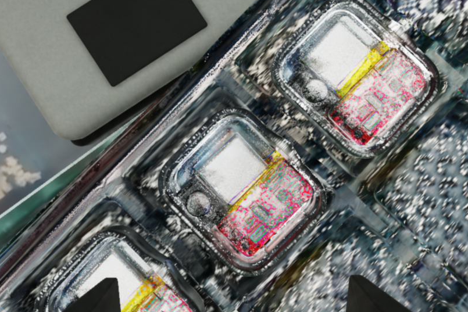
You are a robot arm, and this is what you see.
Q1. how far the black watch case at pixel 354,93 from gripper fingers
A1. ~6.8 cm

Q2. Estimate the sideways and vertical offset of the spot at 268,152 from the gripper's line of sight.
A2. 1.1 cm right, 2.2 cm up

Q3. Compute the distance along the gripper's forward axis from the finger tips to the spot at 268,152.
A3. ~3.7 cm

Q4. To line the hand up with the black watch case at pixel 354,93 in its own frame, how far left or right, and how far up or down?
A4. 3.8 cm right, 4.1 cm up

